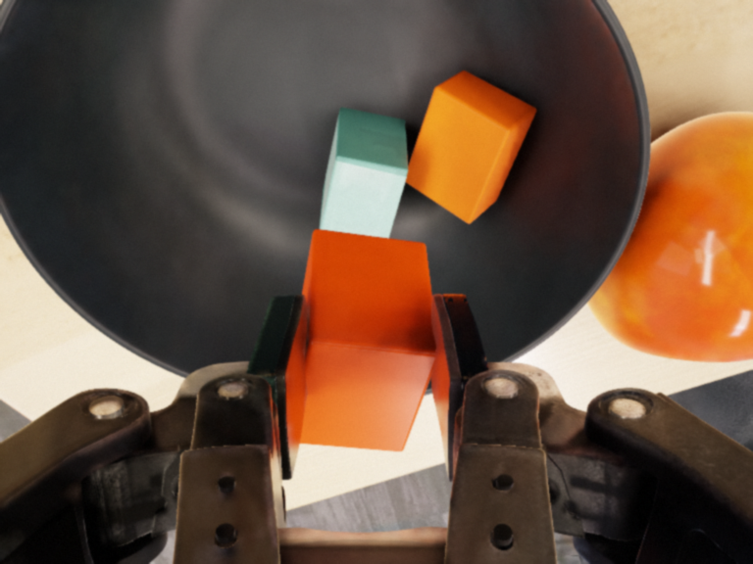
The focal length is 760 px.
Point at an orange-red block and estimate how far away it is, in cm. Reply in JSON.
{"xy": [391, 341], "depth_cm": 15.7}
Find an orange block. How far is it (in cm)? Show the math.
Position in the image: (448, 140)
Endpoints: (438, 204), (492, 85)
Apparent size = sqrt((492 - 438)^2 + (204 - 85)^2) = 131 px
Real size: about 4.1 cm
Distance = focal length * real size / apparent size = 760 * 4.1 / 131 = 23.8 cm
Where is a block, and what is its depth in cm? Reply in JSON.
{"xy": [369, 178], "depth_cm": 23.0}
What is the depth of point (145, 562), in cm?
11.9
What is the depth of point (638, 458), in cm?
10.9
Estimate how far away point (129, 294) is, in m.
0.245
